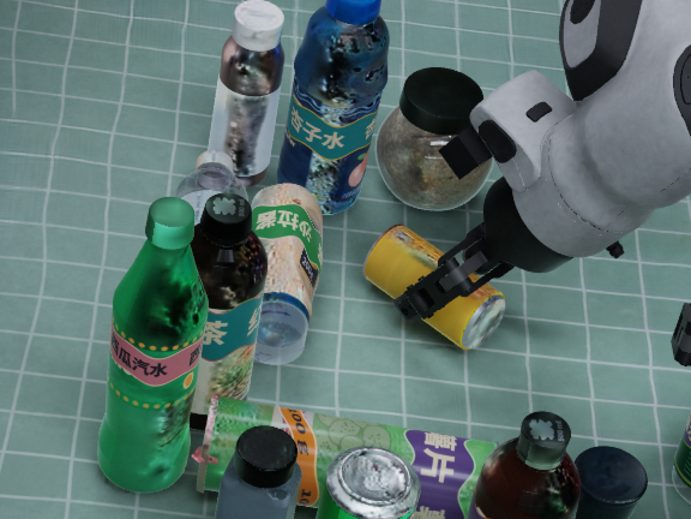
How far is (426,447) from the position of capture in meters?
1.481

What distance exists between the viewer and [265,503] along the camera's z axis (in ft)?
4.552

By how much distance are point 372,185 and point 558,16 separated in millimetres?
302

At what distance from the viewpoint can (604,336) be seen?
1.676m

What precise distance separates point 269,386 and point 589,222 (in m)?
0.278

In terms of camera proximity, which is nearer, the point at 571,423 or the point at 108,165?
the point at 571,423

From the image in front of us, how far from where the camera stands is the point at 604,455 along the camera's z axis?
4.647ft

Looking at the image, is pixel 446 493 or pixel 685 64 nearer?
pixel 685 64

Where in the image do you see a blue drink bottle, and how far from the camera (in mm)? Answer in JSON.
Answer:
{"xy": [348, 78], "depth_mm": 1633}

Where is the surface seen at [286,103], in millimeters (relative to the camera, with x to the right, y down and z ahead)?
(-49, -128, 1825)

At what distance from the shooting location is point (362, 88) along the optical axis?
5.386 feet

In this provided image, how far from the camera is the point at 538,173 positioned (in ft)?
4.822

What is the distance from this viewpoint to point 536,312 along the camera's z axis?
1685mm

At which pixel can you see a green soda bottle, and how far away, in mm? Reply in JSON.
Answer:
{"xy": [144, 389], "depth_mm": 1427}

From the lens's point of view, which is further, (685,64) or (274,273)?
(274,273)

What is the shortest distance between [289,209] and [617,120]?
1.053 feet

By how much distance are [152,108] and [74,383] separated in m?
0.310

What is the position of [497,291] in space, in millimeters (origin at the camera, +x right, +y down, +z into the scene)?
(112, 23, 1629)

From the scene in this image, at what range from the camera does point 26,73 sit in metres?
1.801
